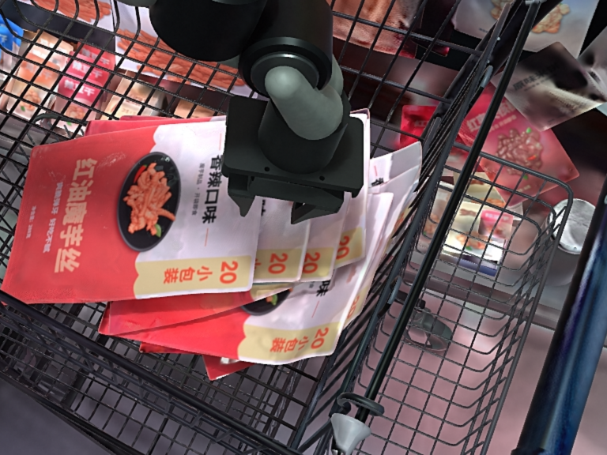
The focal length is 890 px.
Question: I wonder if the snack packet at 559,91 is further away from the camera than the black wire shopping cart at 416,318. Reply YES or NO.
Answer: NO

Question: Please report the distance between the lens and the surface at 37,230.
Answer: That's 2.9 ft.

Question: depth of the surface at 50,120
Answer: 5.2 ft from the camera.

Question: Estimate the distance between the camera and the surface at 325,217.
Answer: The camera is 2.6 ft from the surface at 325,217.

